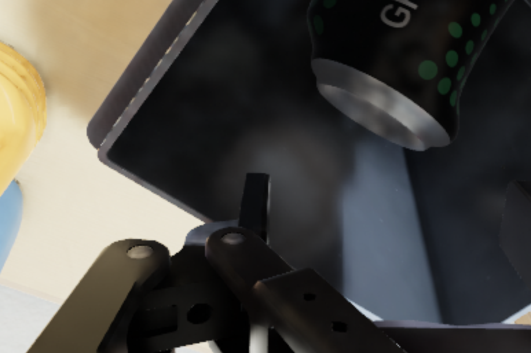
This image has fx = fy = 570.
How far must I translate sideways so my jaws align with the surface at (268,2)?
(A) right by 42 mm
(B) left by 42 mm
(B) left by 42 mm
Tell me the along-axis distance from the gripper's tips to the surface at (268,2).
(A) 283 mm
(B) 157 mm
(B) 157 mm
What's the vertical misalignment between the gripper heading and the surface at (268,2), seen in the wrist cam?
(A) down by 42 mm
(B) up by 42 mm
(B) up by 42 mm
